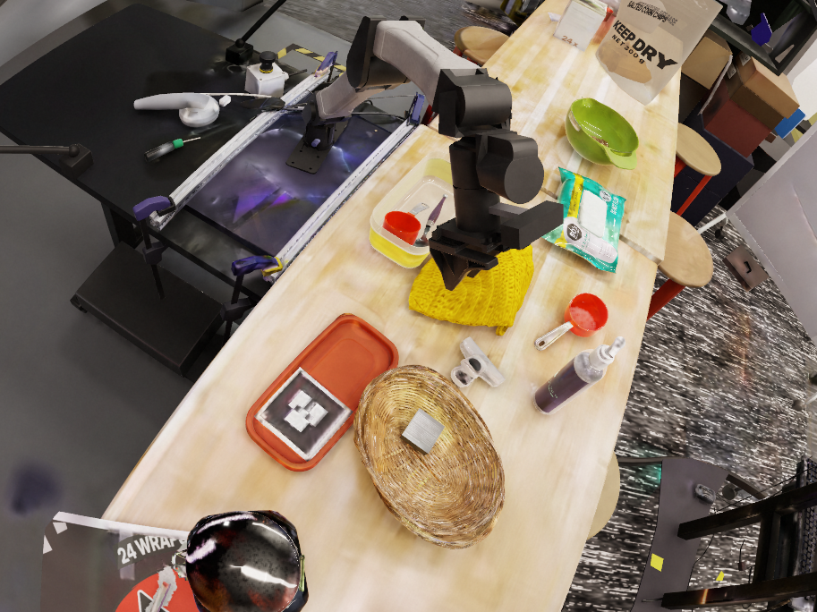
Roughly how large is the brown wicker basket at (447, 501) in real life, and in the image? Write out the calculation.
Physical size ≈ 22.9 cm
Edge pixels: (375, 377), (479, 527)
Size in the image = sqrt((479 - 375)^2 + (527 - 377)^2) = 183 px
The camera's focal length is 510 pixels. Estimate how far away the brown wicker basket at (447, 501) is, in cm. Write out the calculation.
Distance from the camera = focal length * physical size / size in the image = 510 * 22.9 / 183 = 63.8 cm
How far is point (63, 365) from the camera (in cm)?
138.0
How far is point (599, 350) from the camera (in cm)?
64.3
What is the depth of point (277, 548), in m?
0.41
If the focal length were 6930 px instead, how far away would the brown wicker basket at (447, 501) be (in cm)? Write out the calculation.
Distance from the camera = focal length * physical size / size in the image = 6930 * 22.9 / 183 = 867.2 cm
